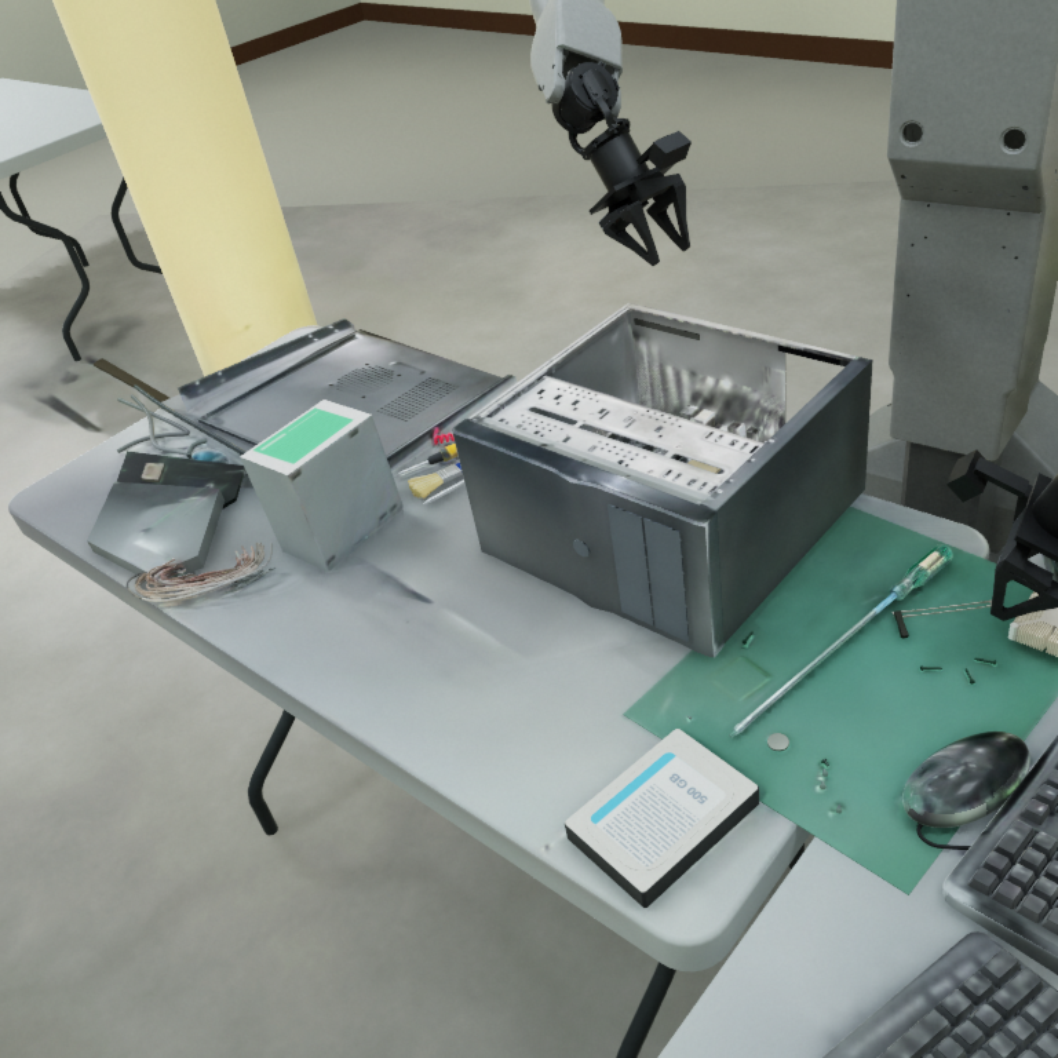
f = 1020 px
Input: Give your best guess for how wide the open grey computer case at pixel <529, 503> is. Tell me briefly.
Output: Best guess: 44.8 cm.
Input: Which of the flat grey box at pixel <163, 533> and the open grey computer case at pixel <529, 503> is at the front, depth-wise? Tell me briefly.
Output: The open grey computer case, I think.
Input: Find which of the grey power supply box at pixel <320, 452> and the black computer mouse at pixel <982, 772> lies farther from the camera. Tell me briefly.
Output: Probably the grey power supply box.
